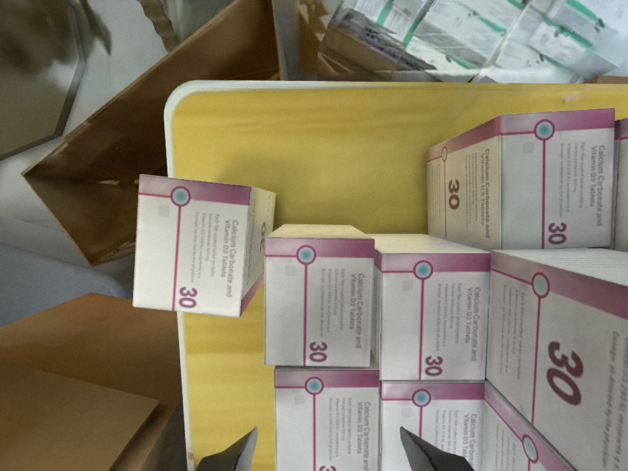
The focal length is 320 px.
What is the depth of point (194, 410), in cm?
25.4
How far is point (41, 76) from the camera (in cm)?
81.5
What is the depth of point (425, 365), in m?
0.15
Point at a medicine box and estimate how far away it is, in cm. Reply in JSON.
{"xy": [199, 233], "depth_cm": 14.6}
